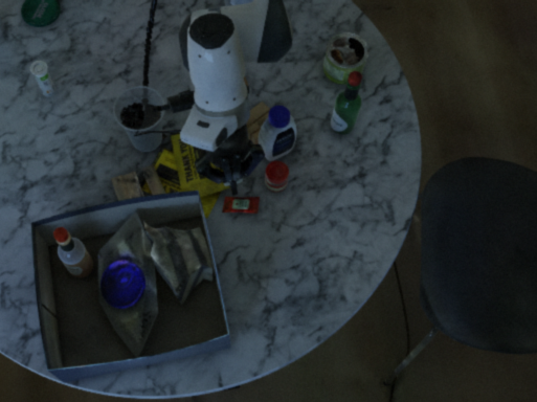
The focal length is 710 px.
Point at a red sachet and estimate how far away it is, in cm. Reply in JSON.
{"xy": [228, 204], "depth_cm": 137.8}
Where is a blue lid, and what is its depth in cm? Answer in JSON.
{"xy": [130, 283], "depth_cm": 126.5}
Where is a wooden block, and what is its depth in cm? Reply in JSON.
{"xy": [150, 170], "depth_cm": 140.1}
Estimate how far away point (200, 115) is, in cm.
115.4
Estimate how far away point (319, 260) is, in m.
1.331
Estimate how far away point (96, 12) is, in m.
1.578
